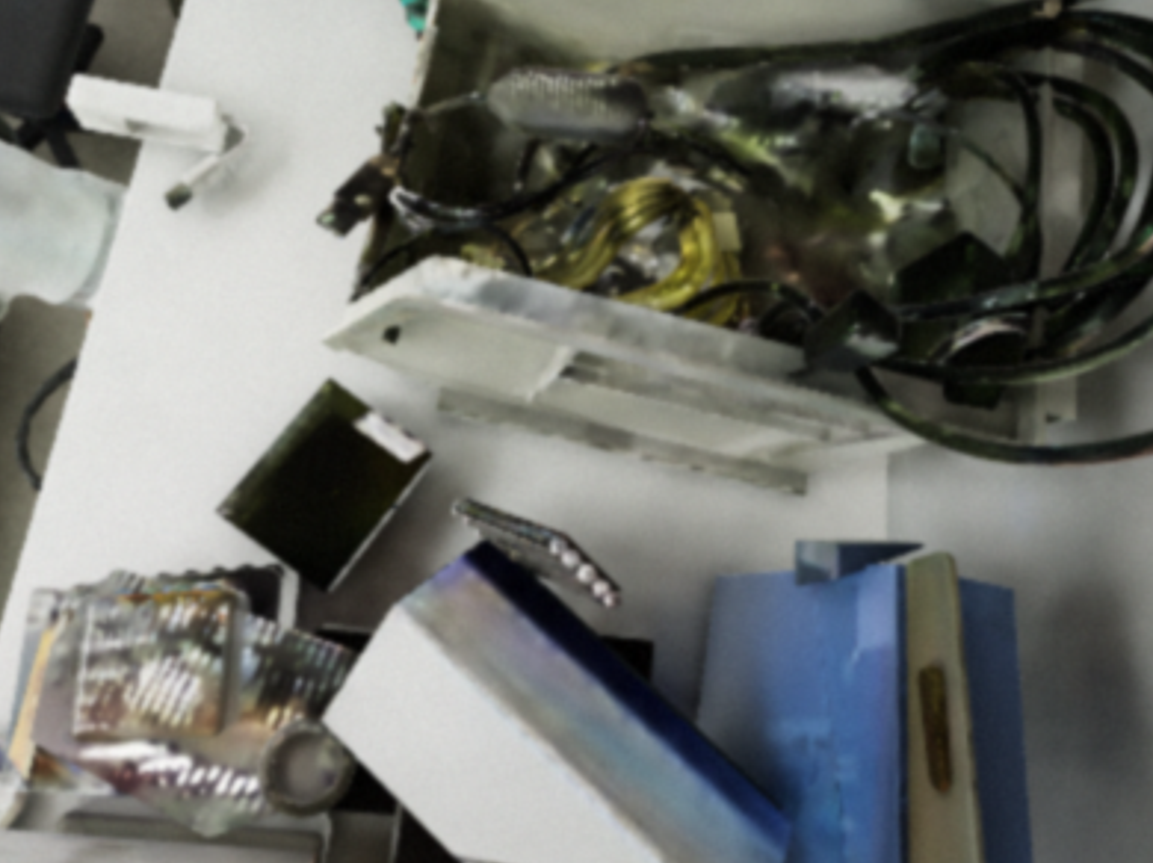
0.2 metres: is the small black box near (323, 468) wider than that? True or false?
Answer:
False.
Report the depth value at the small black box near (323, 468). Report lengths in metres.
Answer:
0.388 metres.
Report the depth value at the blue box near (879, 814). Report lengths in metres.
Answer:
0.259 metres.
